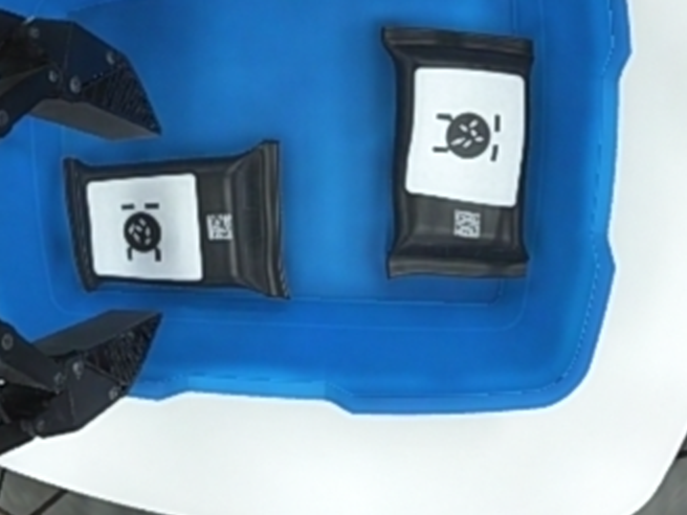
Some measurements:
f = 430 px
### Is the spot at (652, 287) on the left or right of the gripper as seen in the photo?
right

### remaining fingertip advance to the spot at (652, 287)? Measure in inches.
2.4in

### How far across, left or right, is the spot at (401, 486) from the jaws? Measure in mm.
right by 139mm

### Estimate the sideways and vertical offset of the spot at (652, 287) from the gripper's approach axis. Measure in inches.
right by 12.2in, then down by 1.4in

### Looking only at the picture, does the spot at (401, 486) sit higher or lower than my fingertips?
lower

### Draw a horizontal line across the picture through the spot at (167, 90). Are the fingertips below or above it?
below

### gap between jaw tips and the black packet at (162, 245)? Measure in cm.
2.8cm

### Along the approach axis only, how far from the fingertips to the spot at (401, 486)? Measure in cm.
9.0cm

